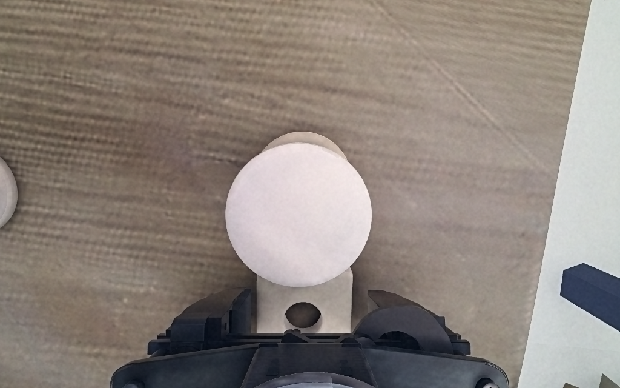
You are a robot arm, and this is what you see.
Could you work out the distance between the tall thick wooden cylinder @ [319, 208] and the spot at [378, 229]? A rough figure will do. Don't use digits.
Ten centimetres
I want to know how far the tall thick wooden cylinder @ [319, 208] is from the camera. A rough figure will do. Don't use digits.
Seven centimetres
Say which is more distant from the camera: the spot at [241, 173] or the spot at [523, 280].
The spot at [523, 280]
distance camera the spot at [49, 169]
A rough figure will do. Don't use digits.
Sixteen centimetres
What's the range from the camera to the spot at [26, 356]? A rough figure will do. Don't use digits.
Seventeen centimetres
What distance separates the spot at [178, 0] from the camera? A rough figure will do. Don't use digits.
Fifteen centimetres
